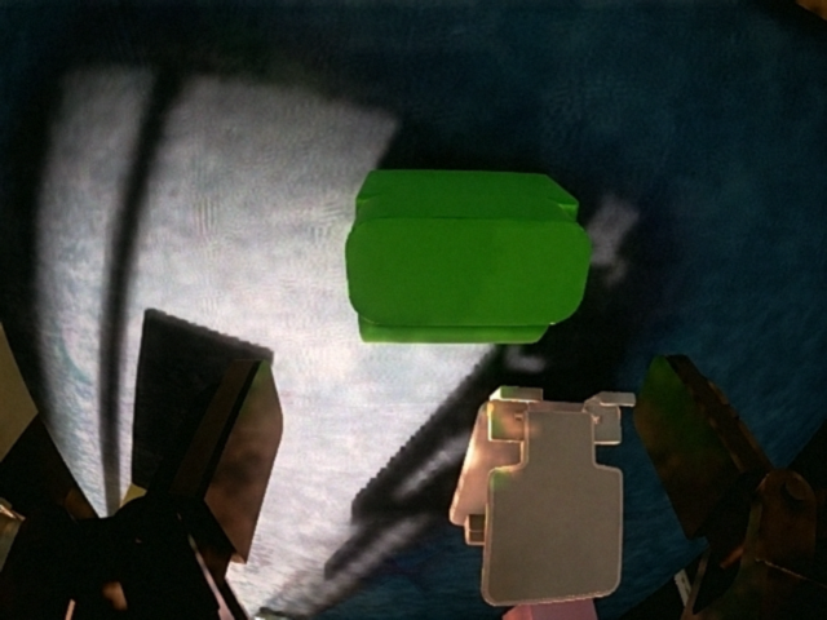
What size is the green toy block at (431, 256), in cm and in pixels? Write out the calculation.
Physical size ~ 6.1 cm
Edges: (345, 256), (590, 256)
Apparent size = 590 - 345 = 245 px
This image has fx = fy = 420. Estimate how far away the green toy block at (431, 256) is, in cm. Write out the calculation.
Distance from the camera = focal length * physical size / apparent size = 420 * 6.1 / 245 = 10.5 cm
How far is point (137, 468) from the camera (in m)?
0.245
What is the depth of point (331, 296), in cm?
17.2
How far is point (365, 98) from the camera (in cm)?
13.2
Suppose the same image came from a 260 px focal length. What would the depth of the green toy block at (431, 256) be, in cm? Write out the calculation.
Distance from the camera = focal length * physical size / apparent size = 260 * 6.1 / 245 = 6.5 cm
